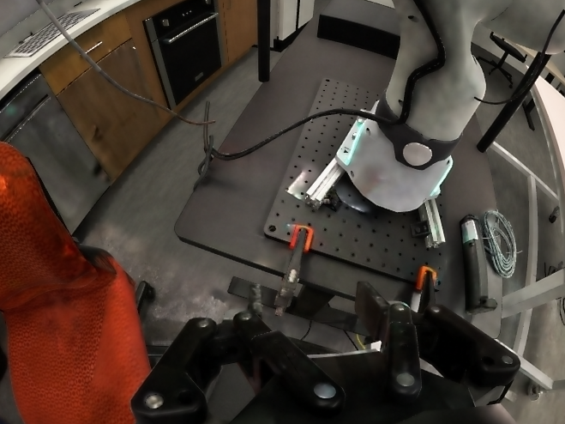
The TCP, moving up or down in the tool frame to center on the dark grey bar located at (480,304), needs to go 10.2cm down.
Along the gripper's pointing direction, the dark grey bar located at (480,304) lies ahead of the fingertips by 12.9cm.
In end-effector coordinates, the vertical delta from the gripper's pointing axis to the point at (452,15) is 21.7cm up.
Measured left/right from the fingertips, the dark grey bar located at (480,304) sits 31.2cm to the right.
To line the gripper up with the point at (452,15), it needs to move 12.3cm to the right.
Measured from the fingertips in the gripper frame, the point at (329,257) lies 7.5cm to the right, 5.1cm down and 22.5cm forward.
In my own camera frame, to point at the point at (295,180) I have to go up.
